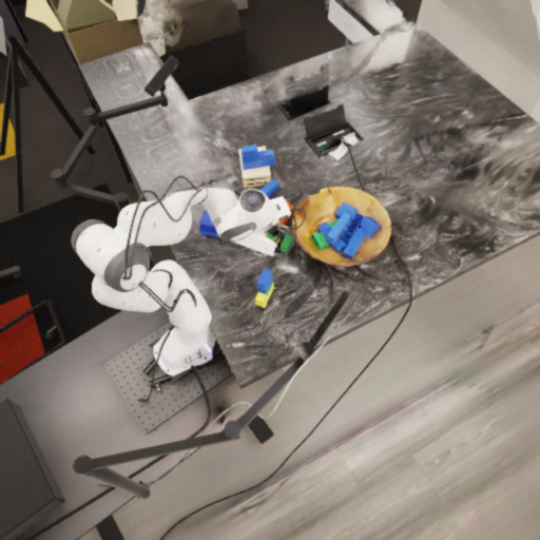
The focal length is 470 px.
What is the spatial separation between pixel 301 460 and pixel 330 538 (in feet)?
1.144

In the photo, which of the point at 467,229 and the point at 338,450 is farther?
the point at 338,450

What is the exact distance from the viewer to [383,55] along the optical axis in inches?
91.43

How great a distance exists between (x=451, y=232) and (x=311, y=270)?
0.555m

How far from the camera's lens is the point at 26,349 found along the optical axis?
102.18 inches

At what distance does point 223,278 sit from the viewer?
167.5cm

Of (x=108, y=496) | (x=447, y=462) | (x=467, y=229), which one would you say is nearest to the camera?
(x=108, y=496)

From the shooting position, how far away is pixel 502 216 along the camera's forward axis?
1796 mm

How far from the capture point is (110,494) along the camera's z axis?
1.471m

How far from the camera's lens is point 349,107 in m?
2.132

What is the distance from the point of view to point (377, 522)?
6.984ft

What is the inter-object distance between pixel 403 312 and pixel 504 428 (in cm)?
75.8

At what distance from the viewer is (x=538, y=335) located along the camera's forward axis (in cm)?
258.3

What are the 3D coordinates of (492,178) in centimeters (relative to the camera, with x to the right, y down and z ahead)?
(89.3, -36.7, 189.6)

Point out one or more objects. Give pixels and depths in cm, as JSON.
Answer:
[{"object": "wooden bowl", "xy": [317, 205], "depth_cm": 178.1}, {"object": "slatted wooden platform", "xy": [261, 174], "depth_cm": 185.0}, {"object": "long blue block", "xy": [336, 233], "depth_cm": 167.8}]

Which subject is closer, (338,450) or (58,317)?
(338,450)

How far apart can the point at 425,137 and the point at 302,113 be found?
0.548 m

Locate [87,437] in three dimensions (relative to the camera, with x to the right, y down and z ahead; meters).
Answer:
(-0.606, 0.554, 1.561)
